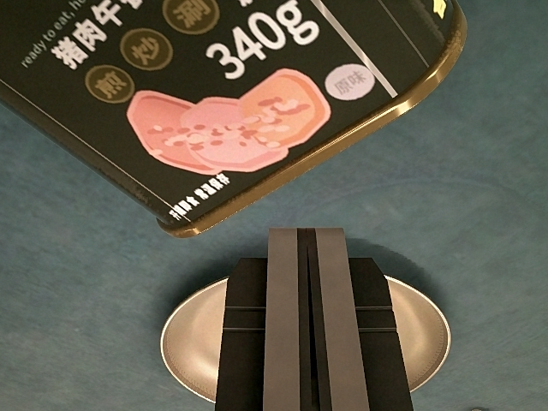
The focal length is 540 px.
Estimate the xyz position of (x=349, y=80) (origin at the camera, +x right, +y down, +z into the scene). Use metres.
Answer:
(0.016, -0.026, 0.113)

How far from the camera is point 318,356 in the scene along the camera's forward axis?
0.079 m

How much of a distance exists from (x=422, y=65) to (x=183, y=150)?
0.183ft

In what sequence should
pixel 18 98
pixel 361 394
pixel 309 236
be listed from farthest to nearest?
1. pixel 18 98
2. pixel 309 236
3. pixel 361 394

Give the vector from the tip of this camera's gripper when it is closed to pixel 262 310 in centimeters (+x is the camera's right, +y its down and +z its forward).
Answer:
(-0.8, 0.2, -1.1)

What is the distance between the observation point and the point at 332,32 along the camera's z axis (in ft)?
0.346

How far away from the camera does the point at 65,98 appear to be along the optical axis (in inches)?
4.57

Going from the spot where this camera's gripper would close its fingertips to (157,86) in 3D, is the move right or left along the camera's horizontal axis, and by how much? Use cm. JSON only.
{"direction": "left", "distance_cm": 3.0}

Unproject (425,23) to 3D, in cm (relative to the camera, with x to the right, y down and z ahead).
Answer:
(3.1, -3.7, 11.1)

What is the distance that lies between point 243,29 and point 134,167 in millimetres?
45

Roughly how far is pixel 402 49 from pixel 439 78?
0.011m

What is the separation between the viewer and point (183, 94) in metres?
0.115

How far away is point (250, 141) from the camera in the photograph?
124 mm

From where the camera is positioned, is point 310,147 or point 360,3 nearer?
point 360,3

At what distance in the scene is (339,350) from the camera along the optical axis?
7.9 cm

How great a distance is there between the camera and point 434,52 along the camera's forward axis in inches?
4.48

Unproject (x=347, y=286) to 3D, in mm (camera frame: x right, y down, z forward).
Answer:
(12, 13, 87)

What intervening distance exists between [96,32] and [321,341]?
0.072 m

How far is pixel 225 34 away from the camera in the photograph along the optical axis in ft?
0.347

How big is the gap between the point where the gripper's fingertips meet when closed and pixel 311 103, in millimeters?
41

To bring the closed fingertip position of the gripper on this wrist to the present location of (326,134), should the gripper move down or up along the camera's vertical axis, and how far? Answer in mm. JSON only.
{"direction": "up", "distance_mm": 31}

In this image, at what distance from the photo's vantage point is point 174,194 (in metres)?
0.136

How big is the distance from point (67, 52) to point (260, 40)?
39 mm

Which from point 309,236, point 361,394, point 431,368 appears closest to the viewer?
point 361,394

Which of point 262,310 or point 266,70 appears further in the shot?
point 266,70

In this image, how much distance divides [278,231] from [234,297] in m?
0.014
